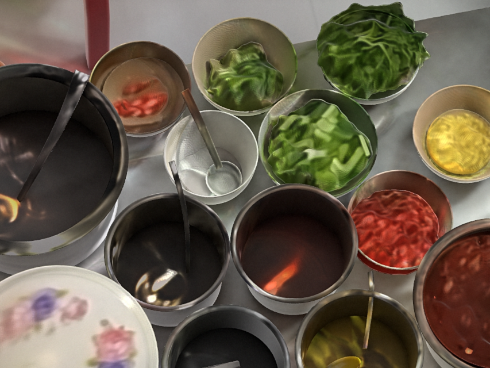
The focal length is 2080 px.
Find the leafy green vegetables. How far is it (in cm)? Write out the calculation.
Pixel: (355, 54)
Edges: (331, 82), (408, 17)
Span in the image = √((408 - 331)² + (82 - 17)²) = 101 px
Physical span ≈ 15.0 cm
Distance = focal length × physical span / span in the image = 2080 × 15.0 / 101 = 308.9 cm
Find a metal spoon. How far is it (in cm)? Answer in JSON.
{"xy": [218, 176], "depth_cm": 290.4}
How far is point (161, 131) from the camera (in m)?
2.906
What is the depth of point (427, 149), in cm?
292.4
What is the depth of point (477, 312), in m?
2.749
